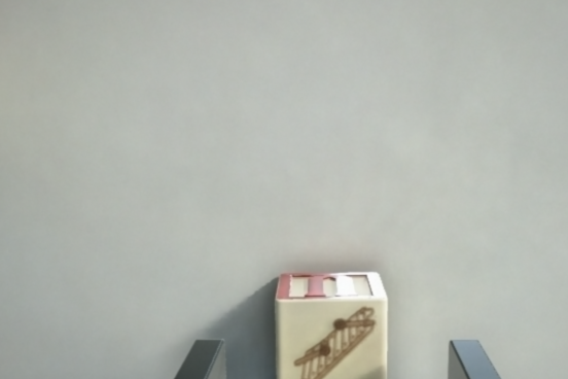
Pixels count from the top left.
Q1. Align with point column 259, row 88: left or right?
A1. Easy: left.

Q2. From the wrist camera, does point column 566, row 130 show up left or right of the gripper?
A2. I'd say right.

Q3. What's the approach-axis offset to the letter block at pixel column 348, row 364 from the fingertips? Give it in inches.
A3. About 0.5 inches, forward only.

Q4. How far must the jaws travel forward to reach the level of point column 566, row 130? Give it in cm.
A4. 4.2 centimeters along the approach axis.

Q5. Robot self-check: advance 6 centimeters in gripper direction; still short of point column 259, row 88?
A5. No.

